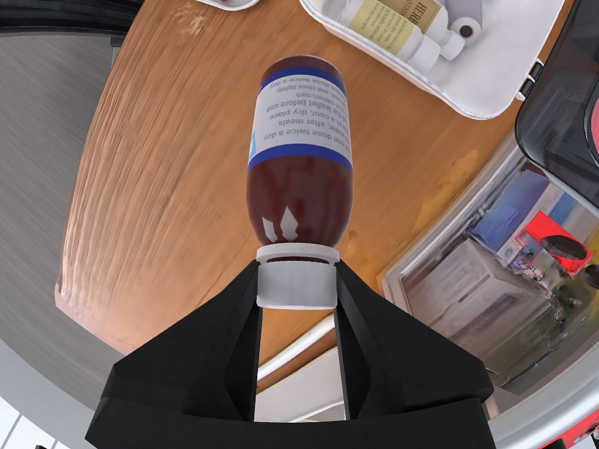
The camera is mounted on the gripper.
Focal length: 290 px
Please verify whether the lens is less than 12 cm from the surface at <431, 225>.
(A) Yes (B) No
(B)
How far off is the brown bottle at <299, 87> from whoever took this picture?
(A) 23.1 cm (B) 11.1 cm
(B)
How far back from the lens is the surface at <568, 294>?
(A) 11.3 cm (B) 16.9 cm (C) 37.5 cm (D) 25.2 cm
(B)
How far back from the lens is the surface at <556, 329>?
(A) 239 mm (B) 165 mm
(B)
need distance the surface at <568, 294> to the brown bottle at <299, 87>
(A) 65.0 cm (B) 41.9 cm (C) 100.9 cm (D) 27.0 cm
(D)
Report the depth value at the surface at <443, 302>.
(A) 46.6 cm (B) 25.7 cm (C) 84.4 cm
(B)
